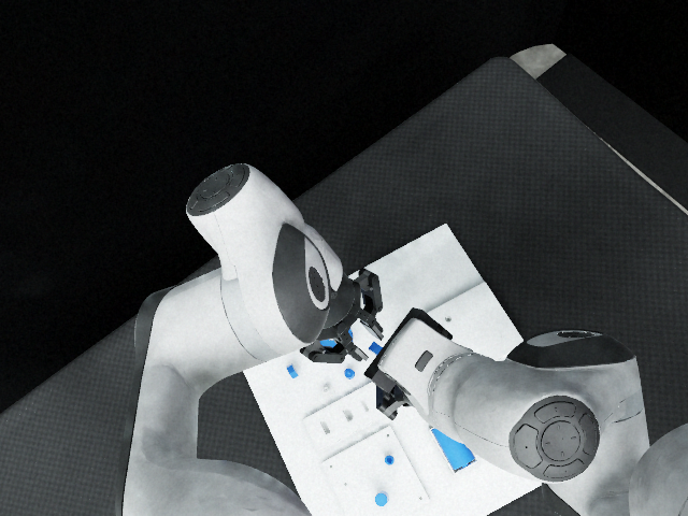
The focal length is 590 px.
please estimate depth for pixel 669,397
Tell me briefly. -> Looks like 81.2 centimetres.
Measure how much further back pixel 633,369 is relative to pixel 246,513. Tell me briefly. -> Approximately 21.0 centimetres.
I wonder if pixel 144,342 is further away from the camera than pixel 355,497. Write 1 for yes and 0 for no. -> 0
